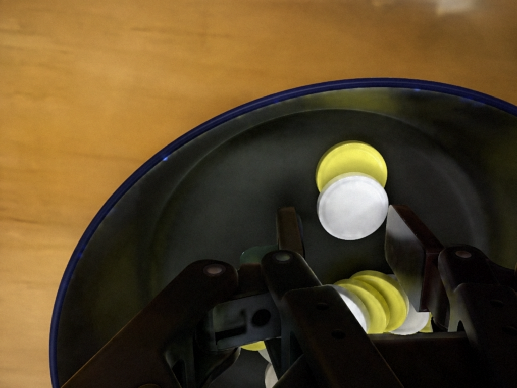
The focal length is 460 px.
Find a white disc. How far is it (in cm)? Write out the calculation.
Pixel: (360, 197)
Opposite edges: (322, 225), (382, 186)
Apparent span = sqrt((382 - 322)^2 + (225 - 186)^2) = 72 px
Physical span: about 2.6 cm
Depth = focal length * physical span / apparent span = 460 * 2.6 / 72 = 16.6 cm
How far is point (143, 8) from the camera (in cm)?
15.9
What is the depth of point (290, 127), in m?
0.168
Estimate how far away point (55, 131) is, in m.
0.173
